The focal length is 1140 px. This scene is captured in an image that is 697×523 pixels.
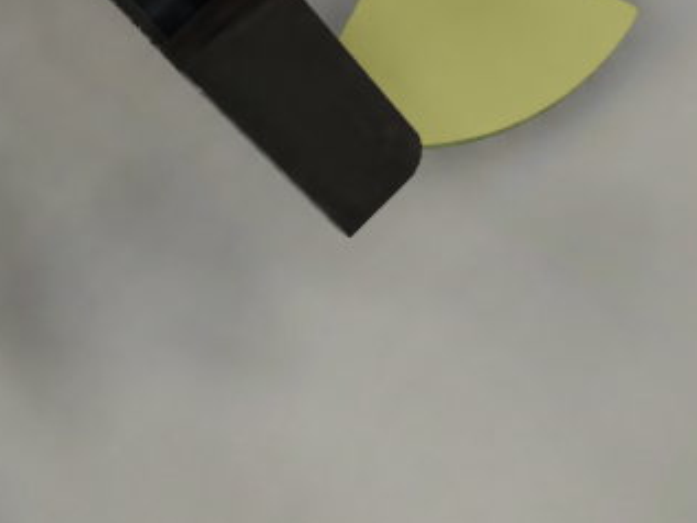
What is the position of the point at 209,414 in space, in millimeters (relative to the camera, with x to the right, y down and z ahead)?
(-15, 16, 122)

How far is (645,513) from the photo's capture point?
0.119 metres

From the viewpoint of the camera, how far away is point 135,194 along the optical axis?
0.406ft

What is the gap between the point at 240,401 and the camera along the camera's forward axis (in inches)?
4.80

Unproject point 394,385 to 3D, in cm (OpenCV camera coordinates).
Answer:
(0.4, 1.3, 12.1)

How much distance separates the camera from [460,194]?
4.79 inches

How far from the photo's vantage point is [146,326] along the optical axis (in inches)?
4.84

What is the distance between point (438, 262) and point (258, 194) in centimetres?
2.0

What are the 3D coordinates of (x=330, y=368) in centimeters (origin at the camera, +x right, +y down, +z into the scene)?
(-0.2, 1.1, 12.2)

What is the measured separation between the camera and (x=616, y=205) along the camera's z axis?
0.121m

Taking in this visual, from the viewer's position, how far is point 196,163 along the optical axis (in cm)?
12.3

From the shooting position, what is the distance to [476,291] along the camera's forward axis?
0.121 meters

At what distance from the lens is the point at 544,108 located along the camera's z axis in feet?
0.387
